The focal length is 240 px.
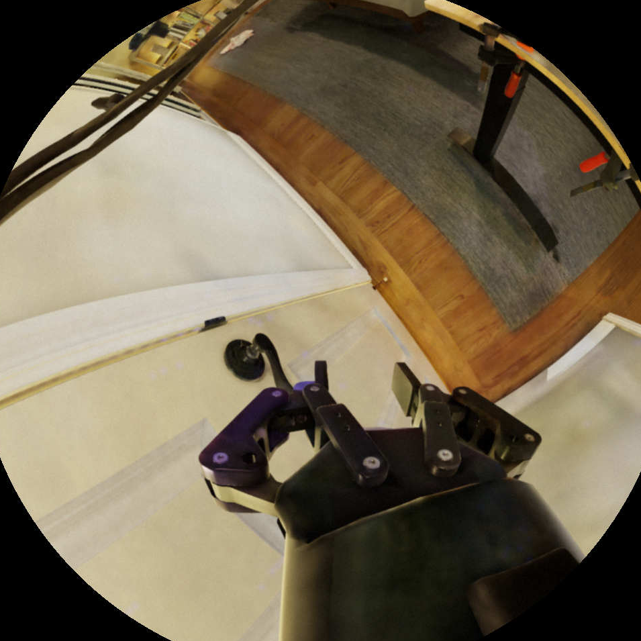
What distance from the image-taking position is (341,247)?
1.063 meters

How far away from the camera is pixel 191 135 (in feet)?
2.398

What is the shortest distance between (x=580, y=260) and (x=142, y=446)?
151.2 cm

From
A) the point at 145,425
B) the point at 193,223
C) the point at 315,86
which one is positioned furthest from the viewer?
the point at 315,86

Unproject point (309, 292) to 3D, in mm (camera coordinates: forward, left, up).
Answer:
(581, 28, 68)

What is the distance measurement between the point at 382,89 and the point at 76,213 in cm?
141.9

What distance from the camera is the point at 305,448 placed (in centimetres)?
30.4

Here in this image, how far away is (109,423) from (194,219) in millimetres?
423

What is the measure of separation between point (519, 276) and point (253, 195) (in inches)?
45.18

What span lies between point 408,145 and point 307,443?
1.239m

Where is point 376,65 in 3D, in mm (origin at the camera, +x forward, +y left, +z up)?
(785, -307, 1455)

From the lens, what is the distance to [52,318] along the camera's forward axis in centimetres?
13.4

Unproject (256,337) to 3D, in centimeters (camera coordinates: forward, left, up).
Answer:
(29.8, 8.1, -2.1)

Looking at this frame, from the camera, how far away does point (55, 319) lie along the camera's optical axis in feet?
0.450

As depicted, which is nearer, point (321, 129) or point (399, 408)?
point (399, 408)

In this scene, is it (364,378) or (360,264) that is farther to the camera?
(360,264)

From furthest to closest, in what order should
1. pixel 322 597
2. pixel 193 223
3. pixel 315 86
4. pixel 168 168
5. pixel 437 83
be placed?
1. pixel 315 86
2. pixel 437 83
3. pixel 168 168
4. pixel 193 223
5. pixel 322 597

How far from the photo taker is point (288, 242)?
70.0 cm

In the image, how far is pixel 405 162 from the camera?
91.3 centimetres

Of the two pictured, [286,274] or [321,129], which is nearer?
[286,274]

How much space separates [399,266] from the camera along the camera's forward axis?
1.057 metres

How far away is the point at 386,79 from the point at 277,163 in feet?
2.695

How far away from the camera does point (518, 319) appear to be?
2.759 feet
